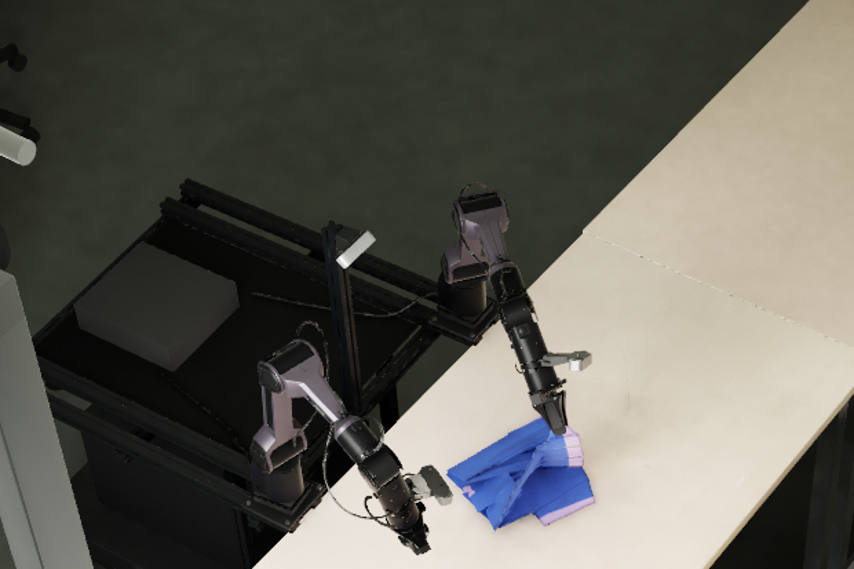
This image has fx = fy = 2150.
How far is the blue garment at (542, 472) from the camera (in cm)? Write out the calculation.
Physical size ≈ 23.9 cm
Edges: (475, 508), (582, 451)
Apparent size = √((582 - 475)² + (508 - 451)²) = 121 px
Distance = focal length × physical size / apparent size = 2150 × 23.9 / 121 = 424.7 cm
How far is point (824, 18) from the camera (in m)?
5.04
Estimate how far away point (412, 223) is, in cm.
582.5
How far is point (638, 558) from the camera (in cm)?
402.3
